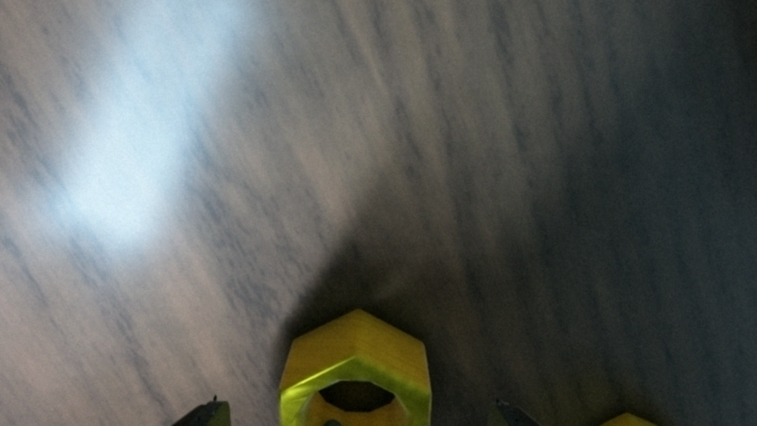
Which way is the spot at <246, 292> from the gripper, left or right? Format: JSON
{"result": "left"}
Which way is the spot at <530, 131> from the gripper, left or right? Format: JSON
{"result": "right"}
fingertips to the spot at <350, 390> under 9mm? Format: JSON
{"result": false}
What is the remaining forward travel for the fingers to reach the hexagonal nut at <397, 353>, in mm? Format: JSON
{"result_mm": 9}
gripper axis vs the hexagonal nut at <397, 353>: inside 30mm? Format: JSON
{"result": true}
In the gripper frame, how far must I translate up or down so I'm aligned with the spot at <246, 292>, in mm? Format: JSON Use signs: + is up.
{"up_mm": 19}
